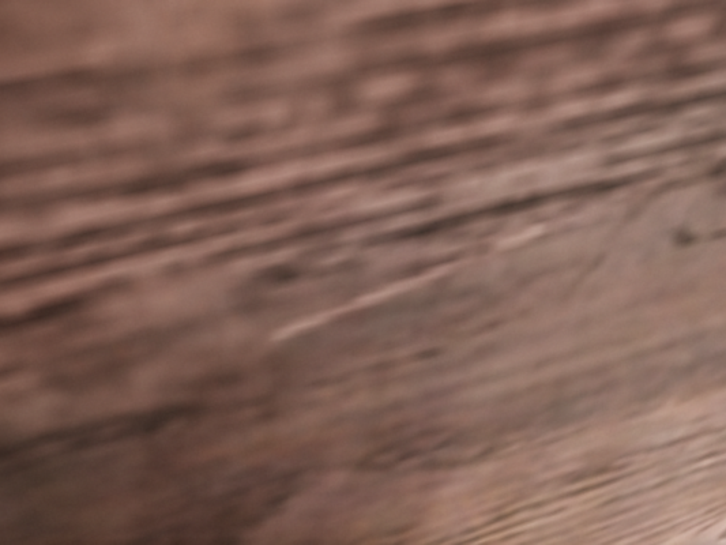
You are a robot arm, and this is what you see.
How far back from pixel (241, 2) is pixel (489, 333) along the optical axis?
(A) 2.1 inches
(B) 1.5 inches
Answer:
(B)
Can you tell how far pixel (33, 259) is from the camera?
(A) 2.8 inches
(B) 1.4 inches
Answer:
(A)
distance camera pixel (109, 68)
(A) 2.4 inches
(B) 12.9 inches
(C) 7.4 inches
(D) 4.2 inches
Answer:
(A)
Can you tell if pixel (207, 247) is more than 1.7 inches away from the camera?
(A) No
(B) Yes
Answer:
(B)
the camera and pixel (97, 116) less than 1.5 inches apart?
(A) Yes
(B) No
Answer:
(B)
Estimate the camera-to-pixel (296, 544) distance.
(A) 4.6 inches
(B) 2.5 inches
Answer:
(A)
